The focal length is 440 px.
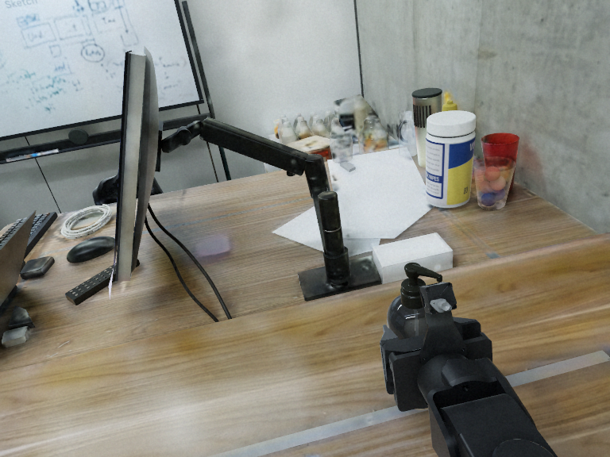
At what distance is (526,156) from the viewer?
108.7 centimetres

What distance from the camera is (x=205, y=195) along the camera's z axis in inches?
53.82

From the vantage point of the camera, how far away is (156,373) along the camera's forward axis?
683 millimetres

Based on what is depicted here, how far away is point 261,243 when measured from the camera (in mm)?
1060

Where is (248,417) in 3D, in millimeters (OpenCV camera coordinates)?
(-76, 253, 587)

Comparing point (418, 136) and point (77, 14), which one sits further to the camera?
point (77, 14)

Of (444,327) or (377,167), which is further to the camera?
(377,167)

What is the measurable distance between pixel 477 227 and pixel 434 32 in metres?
0.79

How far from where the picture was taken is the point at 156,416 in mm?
612

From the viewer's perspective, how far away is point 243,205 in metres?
1.26

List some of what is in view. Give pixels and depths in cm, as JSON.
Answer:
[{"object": "clear cup", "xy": [493, 193], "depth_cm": 100.6}, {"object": "white paper sheets", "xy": [384, 206], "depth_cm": 111.9}, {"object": "wipes canister", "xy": [452, 178], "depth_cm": 102.5}, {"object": "black computer mouse", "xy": [81, 249], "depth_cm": 110.5}]

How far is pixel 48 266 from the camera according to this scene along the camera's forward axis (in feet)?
3.62

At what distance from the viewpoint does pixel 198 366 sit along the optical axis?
68.3 cm

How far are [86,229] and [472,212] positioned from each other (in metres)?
1.03

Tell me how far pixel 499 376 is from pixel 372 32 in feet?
6.56

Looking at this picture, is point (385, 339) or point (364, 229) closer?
point (385, 339)

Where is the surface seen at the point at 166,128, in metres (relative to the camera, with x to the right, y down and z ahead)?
(-0.643, -0.466, 2.038)

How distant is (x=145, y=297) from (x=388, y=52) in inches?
59.24
